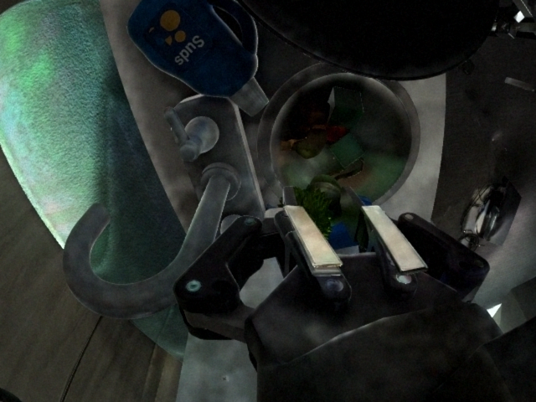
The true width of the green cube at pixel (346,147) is 3 cm.
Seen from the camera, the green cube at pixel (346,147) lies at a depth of 26 cm.
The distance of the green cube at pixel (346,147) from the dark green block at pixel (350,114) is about 4 cm.
